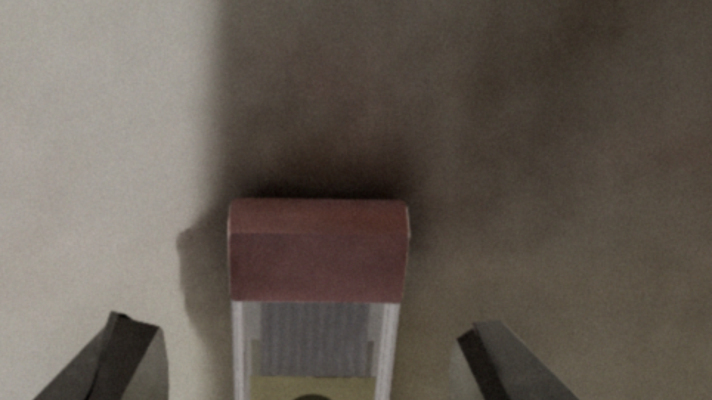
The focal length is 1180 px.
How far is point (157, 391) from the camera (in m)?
0.111
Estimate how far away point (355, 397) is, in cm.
13.5
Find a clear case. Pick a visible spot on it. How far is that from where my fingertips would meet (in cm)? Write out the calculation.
Where the fingertips would meet: pixel (300, 311), depth ≈ 11.1 cm
Clear case: pixel (303, 318), depth ≈ 12.6 cm
Ahead = object depth - fingertip depth = 12.6 - 11.1 = 1.5 cm
Right of the fingertips ≈ 0.0 cm
Down from the fingertips ≈ 0.4 cm
Total distance = √(ahead² + right² + down²) = √(1.5² + 0.0² + 0.4²) = 1.6 cm
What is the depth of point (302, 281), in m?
0.122
